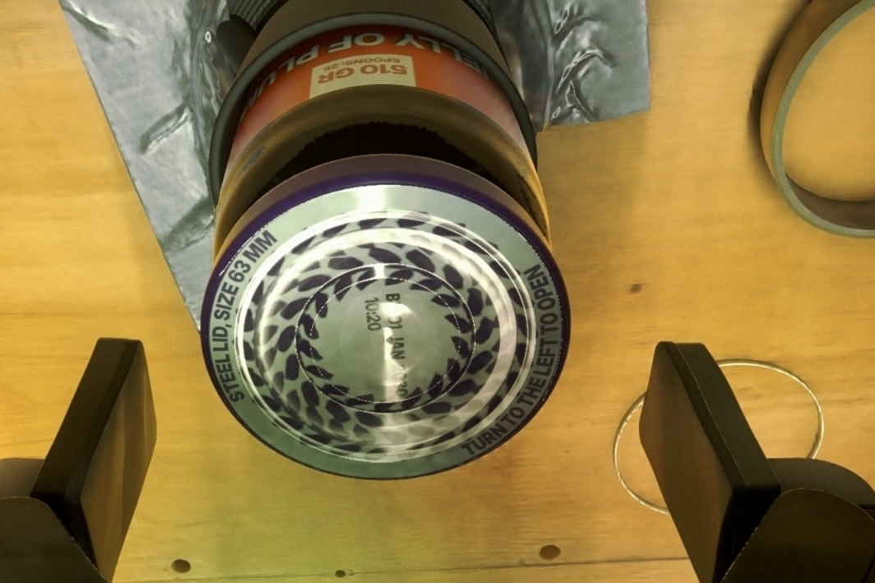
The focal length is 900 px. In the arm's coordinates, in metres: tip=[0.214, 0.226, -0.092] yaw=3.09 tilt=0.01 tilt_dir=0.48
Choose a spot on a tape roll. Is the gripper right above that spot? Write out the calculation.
Tape roll: pixel (799, 38)
Where the gripper would land: (395, 326)
Gap right in the image ≈ 0.117 m
Gap up in the image ≈ 0.020 m
Image right, in the arm's axes = (cos(yaw), sin(yaw)) = (cos(3.09), sin(3.09)) = (-0.999, 0.052)
Image up, in the arm's axes = (-sin(yaw), cos(yaw)) = (-0.052, -0.999)
Move = gap right * image right + gap up * image up = 0.117 * (-0.999, 0.052) + 0.020 * (-0.052, -0.999) = (-0.118, -0.014) m
New position = tip + move = (0.214, 0.226) + (-0.118, -0.014) = (0.096, 0.212) m
Length of the move = sqrt((-0.118)^2 + (-0.014)^2) = 0.119 m
Lined up (within 0.02 m)? 0.119 >= 0.02, so no
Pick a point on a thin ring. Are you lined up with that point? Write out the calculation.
Thin ring: pixel (817, 447)
Where the gripper would land: (395, 326)
Gap right in the image ≈ 0.170 m
Gap up in the image ≈ -0.140 m
Image right, in the arm's axes = (cos(yaw), sin(yaw)) = (cos(3.09), sin(3.09)) = (-0.999, 0.052)
Image up, in the arm's axes = (-sin(yaw), cos(yaw)) = (-0.052, -0.999)
Move = gap right * image right + gap up * image up = 0.170 * (-0.999, 0.052) + (-0.140) * (-0.052, -0.999) = (-0.163, 0.149) m
New position = tip + move = (0.214, 0.226) + (-0.163, 0.149) = (0.051, 0.375) m
Length of the move = sqrt((-0.163)^2 + 0.149^2) = 0.221 m
Lined up (within 0.02 m)? 0.221 >= 0.02, so no
